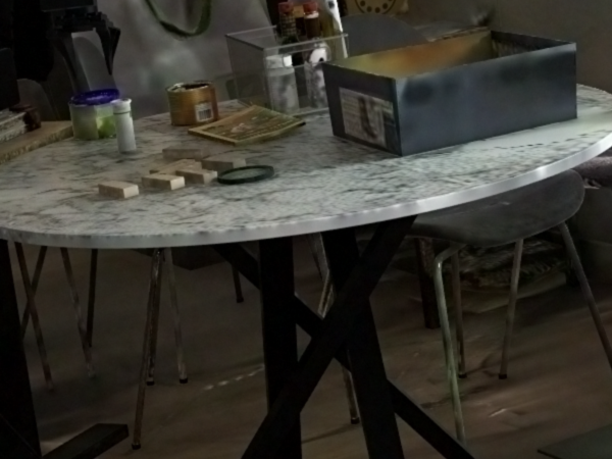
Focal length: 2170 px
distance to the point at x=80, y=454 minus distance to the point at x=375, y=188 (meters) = 1.0
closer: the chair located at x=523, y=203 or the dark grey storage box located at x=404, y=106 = dark grey storage box
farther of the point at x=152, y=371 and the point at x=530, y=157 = point at x=152, y=371
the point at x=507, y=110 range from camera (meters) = 3.3
